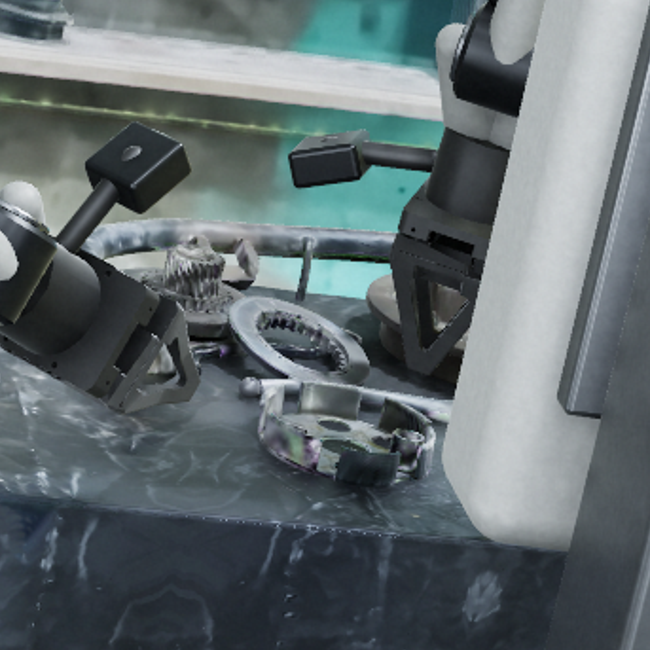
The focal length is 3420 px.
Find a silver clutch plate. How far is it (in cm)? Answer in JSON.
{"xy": [281, 436], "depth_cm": 201.4}
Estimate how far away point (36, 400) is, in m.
2.036
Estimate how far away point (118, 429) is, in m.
2.016
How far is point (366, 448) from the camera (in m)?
2.057
